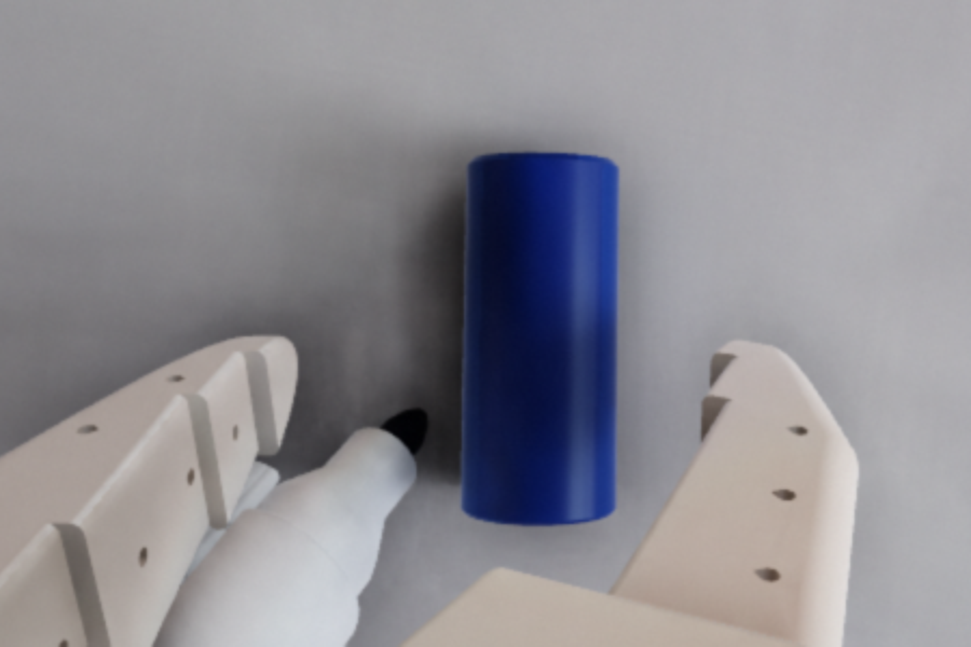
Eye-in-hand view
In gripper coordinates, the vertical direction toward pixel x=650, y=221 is up.
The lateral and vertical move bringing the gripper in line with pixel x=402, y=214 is 18 mm left and 13 mm up.
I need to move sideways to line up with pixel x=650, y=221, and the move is 11 mm right.
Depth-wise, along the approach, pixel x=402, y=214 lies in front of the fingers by 12 mm.
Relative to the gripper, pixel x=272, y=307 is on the left.
